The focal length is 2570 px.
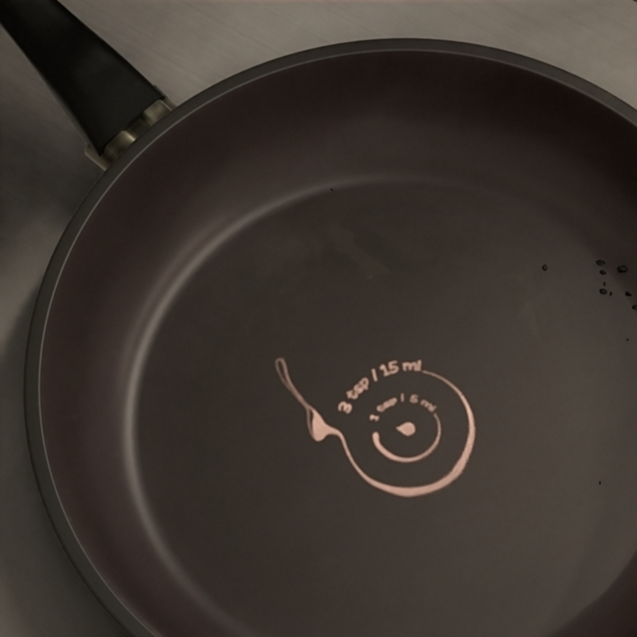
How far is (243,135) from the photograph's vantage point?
3.717 feet

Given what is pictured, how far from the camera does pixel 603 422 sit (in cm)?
110.2

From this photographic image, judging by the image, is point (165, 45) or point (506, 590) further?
point (165, 45)

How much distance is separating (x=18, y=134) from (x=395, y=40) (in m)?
0.182

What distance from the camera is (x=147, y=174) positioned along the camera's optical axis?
110.9 centimetres

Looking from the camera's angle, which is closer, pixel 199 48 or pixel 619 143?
pixel 619 143

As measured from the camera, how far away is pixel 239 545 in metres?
1.083

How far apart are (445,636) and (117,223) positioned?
0.226 m

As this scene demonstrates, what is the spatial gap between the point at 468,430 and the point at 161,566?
144 millimetres

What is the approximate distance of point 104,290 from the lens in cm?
111.1

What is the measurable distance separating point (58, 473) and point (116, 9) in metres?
0.254

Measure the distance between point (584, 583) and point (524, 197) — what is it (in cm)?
18.1

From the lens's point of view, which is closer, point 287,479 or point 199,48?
point 287,479

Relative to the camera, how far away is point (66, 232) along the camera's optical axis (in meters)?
1.083

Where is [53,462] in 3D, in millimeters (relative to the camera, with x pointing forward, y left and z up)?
(1048, 108, -59)

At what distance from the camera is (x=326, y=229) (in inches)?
44.98

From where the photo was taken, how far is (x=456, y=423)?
1103 millimetres

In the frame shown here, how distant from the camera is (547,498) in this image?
108.8 cm

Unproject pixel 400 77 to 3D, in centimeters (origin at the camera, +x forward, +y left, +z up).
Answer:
(112.9, -3.6, 10.6)

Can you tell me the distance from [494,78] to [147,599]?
0.893 feet

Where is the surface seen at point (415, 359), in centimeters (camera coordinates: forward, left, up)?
(111.6, -4.2, -1.8)
